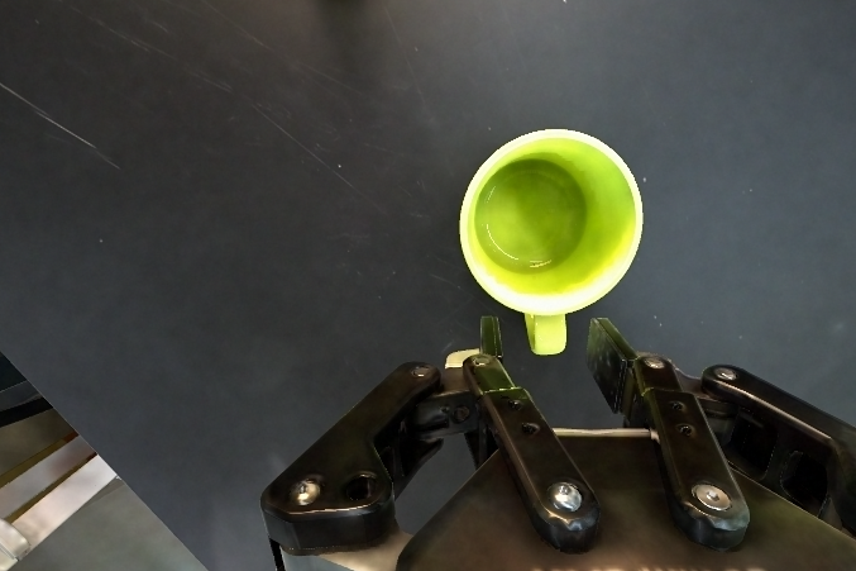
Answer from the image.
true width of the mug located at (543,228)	0.085 m
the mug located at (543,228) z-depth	0.273 m
